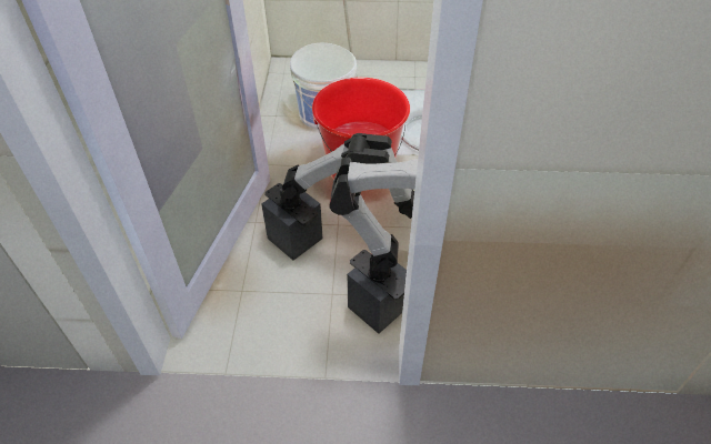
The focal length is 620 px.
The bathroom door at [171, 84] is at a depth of 1.56 m.
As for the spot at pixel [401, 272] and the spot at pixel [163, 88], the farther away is the spot at pixel [401, 272].
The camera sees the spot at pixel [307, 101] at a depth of 2.48 m.
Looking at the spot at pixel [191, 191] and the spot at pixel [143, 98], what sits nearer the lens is the spot at pixel [143, 98].
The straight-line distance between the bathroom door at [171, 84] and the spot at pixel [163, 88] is 0.04 m.
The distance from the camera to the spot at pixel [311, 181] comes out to 1.92 m.
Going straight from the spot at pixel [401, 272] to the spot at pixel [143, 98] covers 0.88 m.
